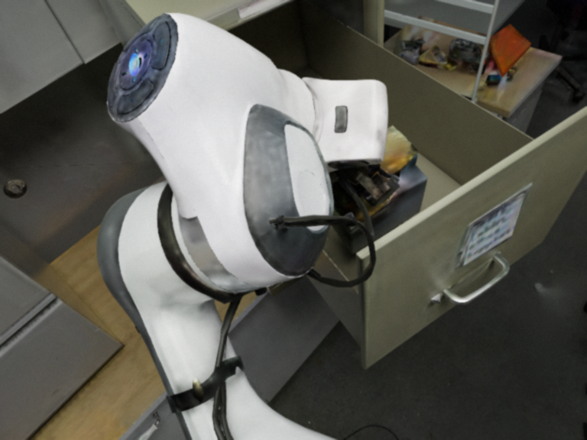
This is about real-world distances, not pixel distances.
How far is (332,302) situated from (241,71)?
1.357 ft

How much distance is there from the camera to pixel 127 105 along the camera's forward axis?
231 mm

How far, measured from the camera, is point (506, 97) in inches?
58.95

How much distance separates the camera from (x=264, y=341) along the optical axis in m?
1.403

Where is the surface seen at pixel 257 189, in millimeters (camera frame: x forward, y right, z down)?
(229, -20, -17)

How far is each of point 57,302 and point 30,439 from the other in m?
0.429

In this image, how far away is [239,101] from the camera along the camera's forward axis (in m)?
0.245

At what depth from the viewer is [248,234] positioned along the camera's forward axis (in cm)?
22.7

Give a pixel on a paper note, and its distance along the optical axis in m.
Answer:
(504, 218), 0.448 m

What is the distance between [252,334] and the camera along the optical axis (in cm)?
131.2

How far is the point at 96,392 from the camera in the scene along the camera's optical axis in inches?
42.22

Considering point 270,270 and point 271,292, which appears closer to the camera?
point 270,270

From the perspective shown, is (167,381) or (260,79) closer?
(260,79)

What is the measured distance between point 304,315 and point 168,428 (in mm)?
598

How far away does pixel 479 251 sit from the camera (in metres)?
0.471

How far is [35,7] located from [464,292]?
46.85 inches

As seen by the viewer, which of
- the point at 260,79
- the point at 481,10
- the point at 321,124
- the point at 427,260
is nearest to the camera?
the point at 260,79

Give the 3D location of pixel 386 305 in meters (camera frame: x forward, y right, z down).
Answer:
(0.436, 0.099, 0.091)
